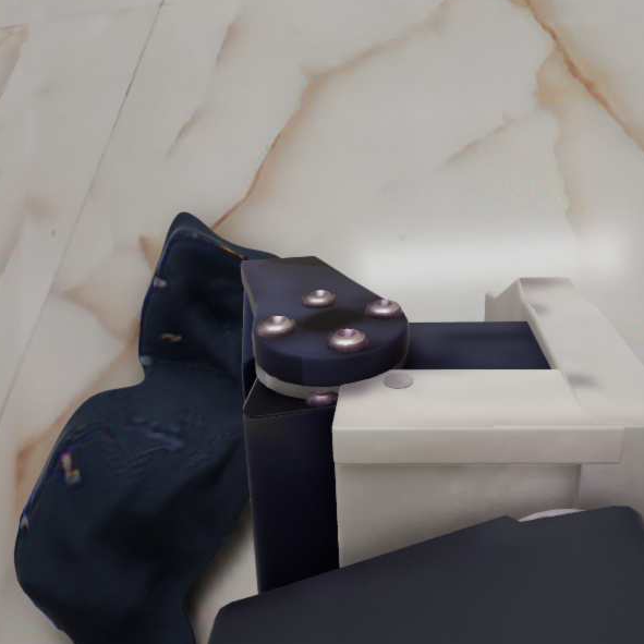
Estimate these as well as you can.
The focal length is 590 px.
By how much should the gripper move forward to bring its tips level with the spot at x=25, y=385 (inches)? Reply in plain English.
The along-axis distance from the fingertips to the spot at x=25, y=385 works out to 5.7 in.
Where is the spot at x=25, y=385 left-right relative to the gripper fingers, and how far (inches)? Reply in plain English.
Measured sideways from the fingers, the position of the spot at x=25, y=385 is 7.8 in left.
